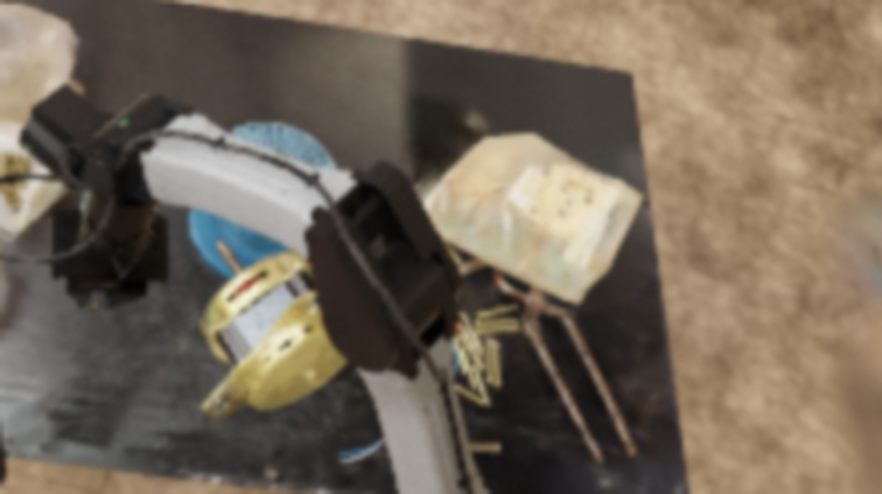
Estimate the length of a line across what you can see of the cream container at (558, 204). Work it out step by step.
True span ≈ 13.8 cm
Edge pixels: (498, 269), (562, 150)
Apparent span = sqrt((562 - 498)^2 + (269 - 150)^2) = 135 px
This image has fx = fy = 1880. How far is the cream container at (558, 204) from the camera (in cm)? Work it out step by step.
Distance = focal length * true span / apparent span = 1880 * 13.8 / 135 = 192.2 cm
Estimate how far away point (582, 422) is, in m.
1.744
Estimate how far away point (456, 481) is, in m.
1.451
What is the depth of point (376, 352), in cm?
136.0
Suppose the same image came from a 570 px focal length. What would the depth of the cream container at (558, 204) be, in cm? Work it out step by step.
Distance = focal length * true span / apparent span = 570 * 13.8 / 135 = 58.3 cm
